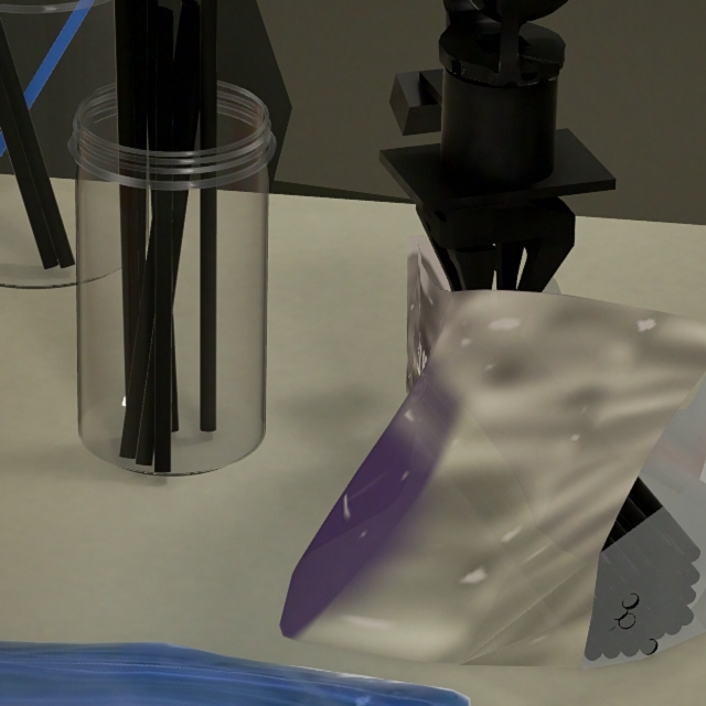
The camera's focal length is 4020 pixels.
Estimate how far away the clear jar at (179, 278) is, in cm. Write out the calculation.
True size ≈ 9.5 cm
Endpoints: (76, 281), (267, 277)
Size in pixels = √((267 - 76)² + (281 - 277)²) = 191 px
Depth = focal length · true size / size in pixels = 4020 · 9.5 / 191 = 199.9 cm
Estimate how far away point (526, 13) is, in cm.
192.9
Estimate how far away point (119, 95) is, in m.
2.008
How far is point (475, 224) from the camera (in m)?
1.980
